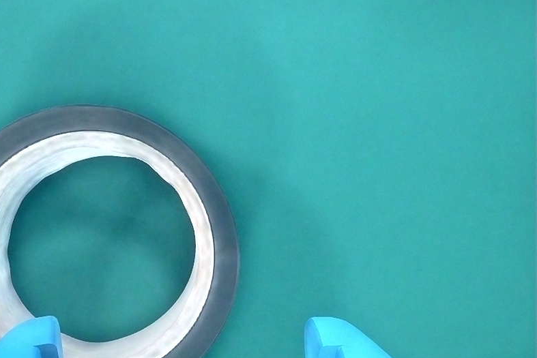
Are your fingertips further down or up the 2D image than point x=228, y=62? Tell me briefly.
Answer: The fingertips are further down in the 2D image.
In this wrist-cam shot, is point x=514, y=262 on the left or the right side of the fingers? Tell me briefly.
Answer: From the hand's current position, point x=514, y=262 is to the right.
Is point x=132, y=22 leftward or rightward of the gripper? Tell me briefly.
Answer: In the photo, point x=132, y=22 is found to the left of the gripper.
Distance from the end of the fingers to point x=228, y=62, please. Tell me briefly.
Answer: The gap from the gripper tips to point x=228, y=62 is around 60 millimeters.
